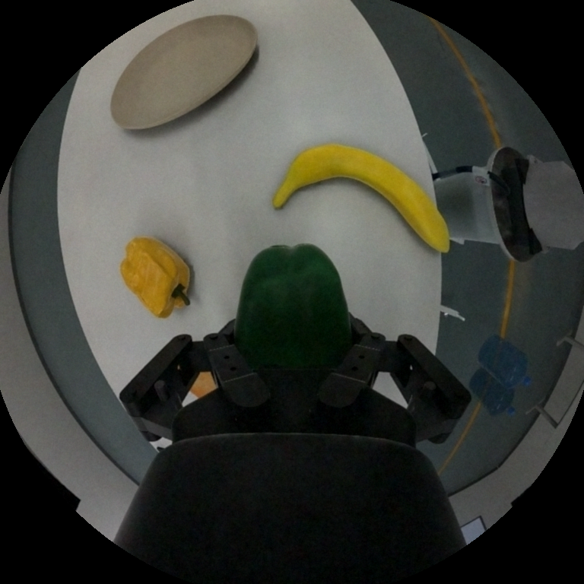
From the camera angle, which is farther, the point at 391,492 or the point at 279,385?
the point at 279,385

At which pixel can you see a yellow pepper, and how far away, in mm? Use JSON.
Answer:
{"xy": [170, 283], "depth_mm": 173}

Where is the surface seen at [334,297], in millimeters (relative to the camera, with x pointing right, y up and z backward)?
(21, -3, -104)

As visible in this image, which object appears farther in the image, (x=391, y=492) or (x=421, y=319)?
(x=421, y=319)

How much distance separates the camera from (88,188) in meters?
0.194

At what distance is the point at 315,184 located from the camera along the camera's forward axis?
0.639 ft

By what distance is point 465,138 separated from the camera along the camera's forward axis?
2.449ft

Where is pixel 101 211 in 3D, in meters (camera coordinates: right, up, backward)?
(-0.279, 0.118, -0.205)

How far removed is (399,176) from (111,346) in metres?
0.474

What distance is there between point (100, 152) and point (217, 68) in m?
0.215

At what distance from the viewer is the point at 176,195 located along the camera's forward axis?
7.91 inches

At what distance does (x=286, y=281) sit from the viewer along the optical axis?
103 mm

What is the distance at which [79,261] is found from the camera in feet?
0.747

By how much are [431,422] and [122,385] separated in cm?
46.9

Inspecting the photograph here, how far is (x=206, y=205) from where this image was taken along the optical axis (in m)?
0.204

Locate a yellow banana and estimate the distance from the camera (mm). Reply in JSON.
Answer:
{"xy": [396, 183], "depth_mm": 162}

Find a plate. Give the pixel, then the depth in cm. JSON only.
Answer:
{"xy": [192, 85], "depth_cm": 15.4}

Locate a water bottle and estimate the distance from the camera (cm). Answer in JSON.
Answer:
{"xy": [503, 361], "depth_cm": 86.6}

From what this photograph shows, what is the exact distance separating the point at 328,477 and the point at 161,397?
0.076 m

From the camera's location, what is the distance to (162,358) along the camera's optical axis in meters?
0.085

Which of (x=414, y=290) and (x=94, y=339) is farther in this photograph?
(x=94, y=339)
